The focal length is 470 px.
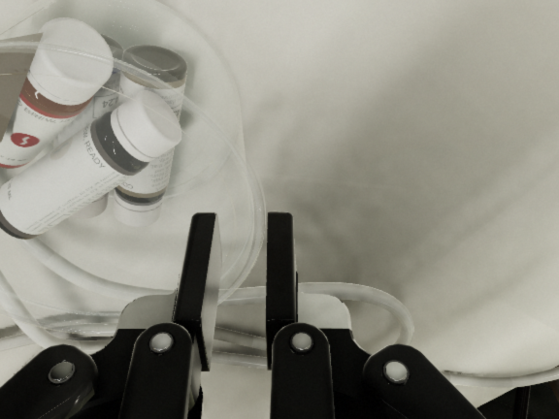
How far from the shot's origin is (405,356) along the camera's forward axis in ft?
0.307

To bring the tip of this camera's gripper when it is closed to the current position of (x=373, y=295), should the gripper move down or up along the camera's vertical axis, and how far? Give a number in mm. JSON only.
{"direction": "down", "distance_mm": 34}

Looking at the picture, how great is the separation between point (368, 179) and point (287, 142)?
0.046 m

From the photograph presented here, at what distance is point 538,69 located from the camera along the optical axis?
0.199m

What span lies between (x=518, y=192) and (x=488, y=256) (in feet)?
0.157

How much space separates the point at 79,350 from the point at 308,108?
0.144 m

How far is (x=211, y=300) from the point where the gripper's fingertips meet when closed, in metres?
0.025

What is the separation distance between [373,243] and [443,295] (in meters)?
0.070

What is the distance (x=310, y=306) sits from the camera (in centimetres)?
10.9

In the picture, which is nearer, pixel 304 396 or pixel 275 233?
pixel 304 396

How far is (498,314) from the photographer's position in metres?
0.313

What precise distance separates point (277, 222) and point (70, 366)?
5.9 centimetres

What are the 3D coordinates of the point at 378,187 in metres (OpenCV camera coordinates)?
(0.050, -0.011, 0.238)

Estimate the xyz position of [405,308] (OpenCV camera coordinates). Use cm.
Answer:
(6.6, 5.3, 25.1)

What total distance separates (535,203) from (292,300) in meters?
0.195

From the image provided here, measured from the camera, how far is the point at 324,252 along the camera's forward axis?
267mm

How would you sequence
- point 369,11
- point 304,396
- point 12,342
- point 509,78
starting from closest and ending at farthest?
point 304,396
point 369,11
point 509,78
point 12,342

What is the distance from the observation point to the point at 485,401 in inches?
15.44

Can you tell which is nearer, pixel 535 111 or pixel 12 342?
pixel 535 111

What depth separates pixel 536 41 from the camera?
0.191 meters

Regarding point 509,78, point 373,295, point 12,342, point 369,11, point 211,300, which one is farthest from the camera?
point 12,342

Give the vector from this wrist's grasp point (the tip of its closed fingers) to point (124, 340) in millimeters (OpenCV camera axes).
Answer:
(-23, 20, -36)

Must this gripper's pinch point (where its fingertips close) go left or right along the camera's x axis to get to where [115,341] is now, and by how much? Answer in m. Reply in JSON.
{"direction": "left", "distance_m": 0.025}

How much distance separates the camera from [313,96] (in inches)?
8.00

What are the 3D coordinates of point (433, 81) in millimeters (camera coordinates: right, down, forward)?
(65, -54, 201)

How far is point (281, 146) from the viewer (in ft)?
0.719

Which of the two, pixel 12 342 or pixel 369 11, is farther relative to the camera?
pixel 12 342
